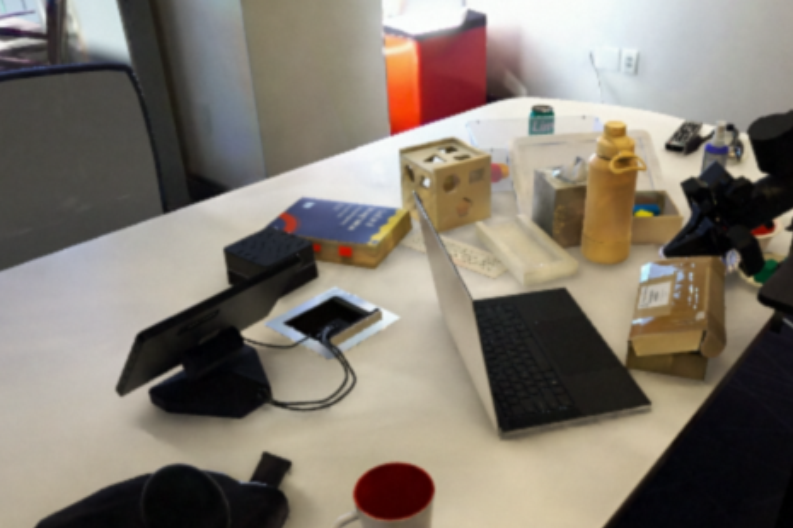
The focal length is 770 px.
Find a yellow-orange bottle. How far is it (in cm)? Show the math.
Location: (614, 217)
Opposite edges: (585, 206), (632, 211)
Size in pixels = √((632 − 585)² + (211 − 206)²) = 47 px
True size ≈ 8.7 cm
Depth = focal length × true size / size in pixels = 770 × 8.7 / 47 = 142.5 cm
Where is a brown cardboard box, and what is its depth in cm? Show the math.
Location: (689, 309)
Opposite edges: (634, 306), (724, 321)
Size in pixels = √((724 − 634)² + (321 − 306)²) = 91 px
True size ≈ 14.5 cm
Depth = focal length × true size / size in pixels = 770 × 14.5 / 91 = 122.7 cm
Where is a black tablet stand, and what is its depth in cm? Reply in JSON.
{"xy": [196, 344], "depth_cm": 107.5}
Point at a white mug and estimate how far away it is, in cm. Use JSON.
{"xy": [410, 506], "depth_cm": 88.4}
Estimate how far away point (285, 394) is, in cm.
113.0
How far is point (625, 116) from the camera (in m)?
2.23
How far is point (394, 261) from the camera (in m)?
1.48
